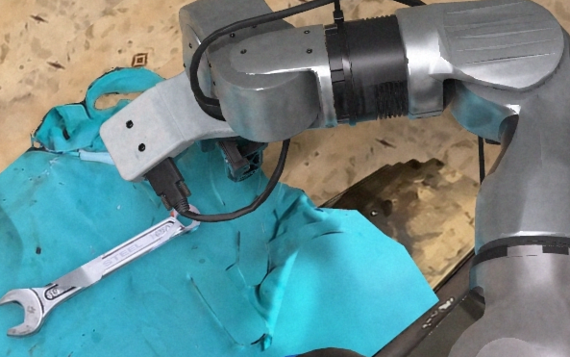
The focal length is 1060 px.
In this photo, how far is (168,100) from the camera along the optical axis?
710 millimetres

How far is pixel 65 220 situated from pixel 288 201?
0.178 m

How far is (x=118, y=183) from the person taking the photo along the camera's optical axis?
0.852m

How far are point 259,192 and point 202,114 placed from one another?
0.162m

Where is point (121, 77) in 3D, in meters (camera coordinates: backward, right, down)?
(-0.890, -0.137, -0.085)

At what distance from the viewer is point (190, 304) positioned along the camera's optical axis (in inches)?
32.13

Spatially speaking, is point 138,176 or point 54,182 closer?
point 138,176

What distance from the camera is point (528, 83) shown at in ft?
1.908

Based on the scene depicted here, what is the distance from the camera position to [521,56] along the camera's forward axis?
0.586 m

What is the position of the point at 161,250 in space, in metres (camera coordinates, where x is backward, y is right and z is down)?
(-0.832, -0.097, 0.057)

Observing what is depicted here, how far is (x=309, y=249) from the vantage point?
0.841m

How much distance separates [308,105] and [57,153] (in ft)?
1.028

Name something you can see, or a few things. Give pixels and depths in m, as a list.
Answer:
- silver open end wrench (120, 258): 0.821 m

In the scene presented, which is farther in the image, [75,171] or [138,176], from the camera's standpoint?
[75,171]

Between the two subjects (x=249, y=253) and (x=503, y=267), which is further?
(x=249, y=253)

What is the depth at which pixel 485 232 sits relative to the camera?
1.849 feet

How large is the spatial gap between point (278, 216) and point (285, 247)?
0.090 feet

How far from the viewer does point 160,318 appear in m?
0.810
